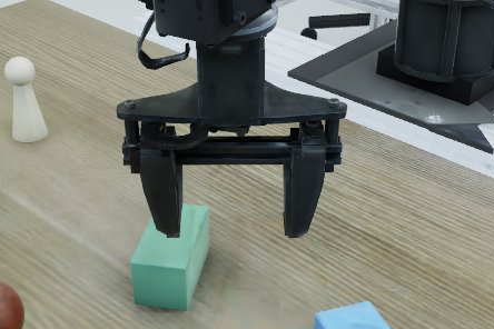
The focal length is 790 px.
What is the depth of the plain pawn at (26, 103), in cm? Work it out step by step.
True size ≈ 6.1 cm
Opposite edges: (20, 56), (31, 142)
Apparent size = √((31 − 20)² + (142 − 56)²) = 87 px
Distance = focal length × true size / apparent size = 790 × 6.1 / 87 = 55.4 cm
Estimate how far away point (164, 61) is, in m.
0.334
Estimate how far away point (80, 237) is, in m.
0.470
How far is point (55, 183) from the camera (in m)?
0.519
